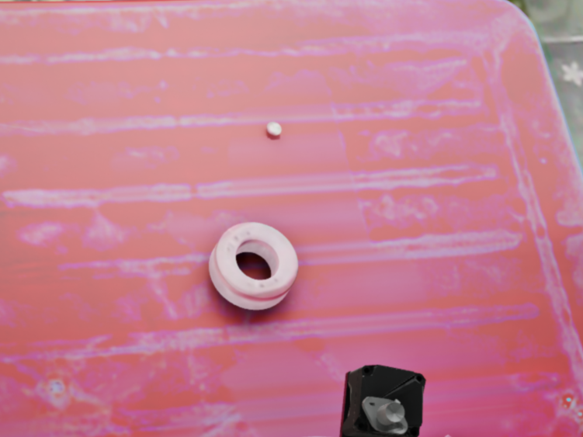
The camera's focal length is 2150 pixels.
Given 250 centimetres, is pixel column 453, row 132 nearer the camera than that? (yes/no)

yes

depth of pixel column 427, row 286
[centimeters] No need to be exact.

109 centimetres

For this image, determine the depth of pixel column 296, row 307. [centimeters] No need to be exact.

106 centimetres

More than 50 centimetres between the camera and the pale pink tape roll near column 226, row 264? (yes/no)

yes

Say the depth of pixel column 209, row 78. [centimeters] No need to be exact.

111 centimetres

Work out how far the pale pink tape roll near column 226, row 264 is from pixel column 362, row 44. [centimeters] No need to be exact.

17 centimetres

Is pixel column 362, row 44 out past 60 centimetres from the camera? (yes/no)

yes

